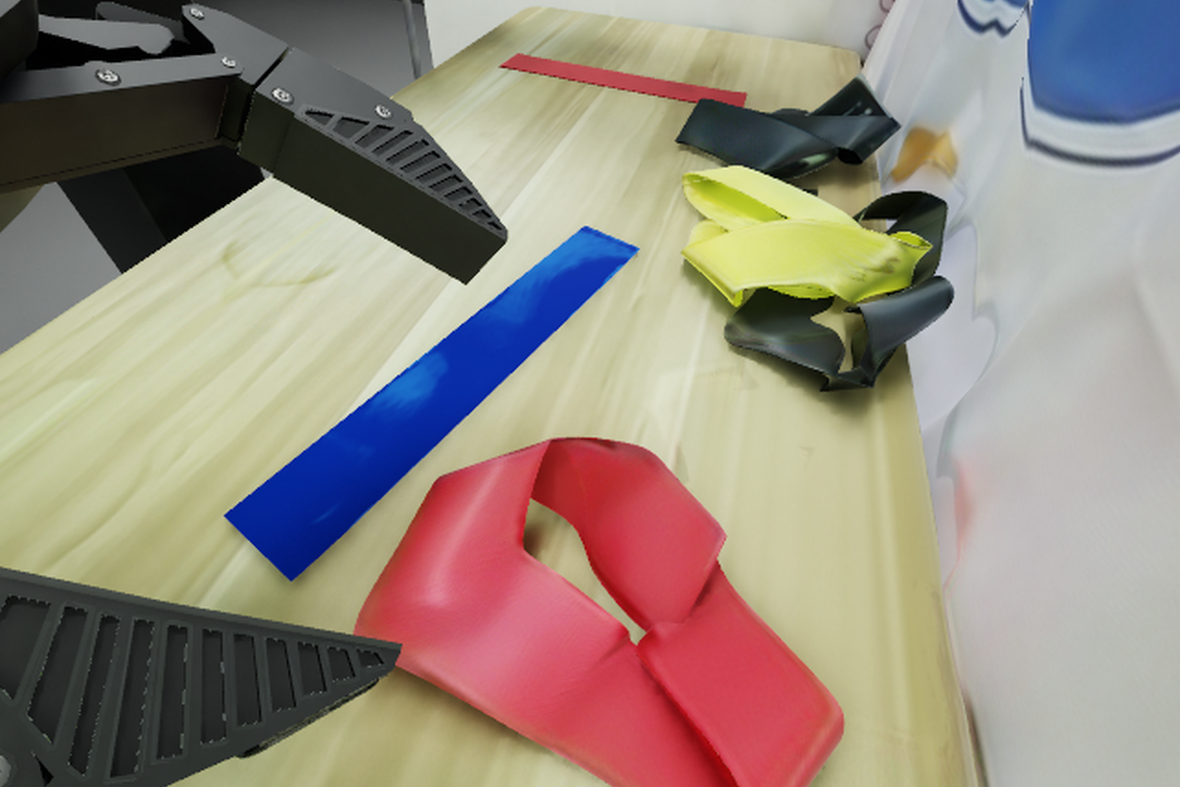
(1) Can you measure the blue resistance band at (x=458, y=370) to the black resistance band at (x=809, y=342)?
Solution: 21.3 cm
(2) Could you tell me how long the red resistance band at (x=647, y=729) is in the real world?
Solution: 16.4 cm
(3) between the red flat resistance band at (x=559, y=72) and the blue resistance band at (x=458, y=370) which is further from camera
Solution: The red flat resistance band
